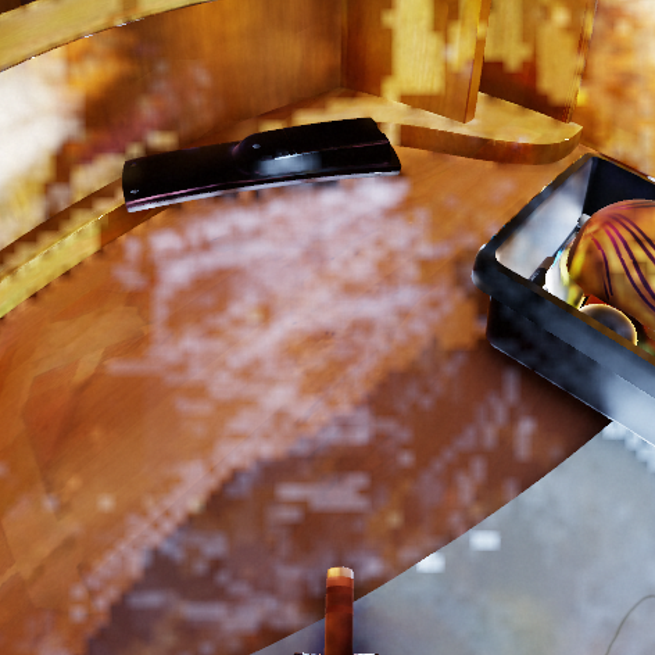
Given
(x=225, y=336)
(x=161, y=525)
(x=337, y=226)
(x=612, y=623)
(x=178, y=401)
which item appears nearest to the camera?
(x=612, y=623)

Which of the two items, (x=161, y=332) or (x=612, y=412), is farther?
(x=161, y=332)

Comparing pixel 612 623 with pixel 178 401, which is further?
pixel 178 401

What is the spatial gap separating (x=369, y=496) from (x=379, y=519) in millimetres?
10

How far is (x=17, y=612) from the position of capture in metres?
0.126

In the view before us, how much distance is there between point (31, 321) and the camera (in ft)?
0.769

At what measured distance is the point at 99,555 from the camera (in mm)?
145

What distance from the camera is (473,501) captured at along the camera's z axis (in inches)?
6.17

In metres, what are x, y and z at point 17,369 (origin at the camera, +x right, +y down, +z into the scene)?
(-0.168, 0.020, 0.209)

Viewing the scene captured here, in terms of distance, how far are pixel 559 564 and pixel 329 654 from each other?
0.290ft

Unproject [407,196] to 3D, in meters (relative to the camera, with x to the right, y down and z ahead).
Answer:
(0.054, -0.091, 0.304)

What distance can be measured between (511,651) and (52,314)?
0.277m

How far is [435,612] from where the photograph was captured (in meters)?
0.128

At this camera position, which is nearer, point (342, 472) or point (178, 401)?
point (342, 472)

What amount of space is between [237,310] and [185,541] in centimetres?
11.9

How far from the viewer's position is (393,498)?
6.29 inches

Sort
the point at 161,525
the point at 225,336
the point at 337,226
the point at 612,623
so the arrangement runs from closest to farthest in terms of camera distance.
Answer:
the point at 612,623, the point at 161,525, the point at 225,336, the point at 337,226

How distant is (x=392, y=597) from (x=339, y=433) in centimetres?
6.8

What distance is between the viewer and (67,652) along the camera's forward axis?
0.118 metres

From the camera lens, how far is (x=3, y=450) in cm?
17.6

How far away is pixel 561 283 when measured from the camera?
189 millimetres

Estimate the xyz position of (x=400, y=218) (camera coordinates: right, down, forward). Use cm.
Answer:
(4.6, -7.0, 28.5)

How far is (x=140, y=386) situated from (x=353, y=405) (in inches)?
3.86
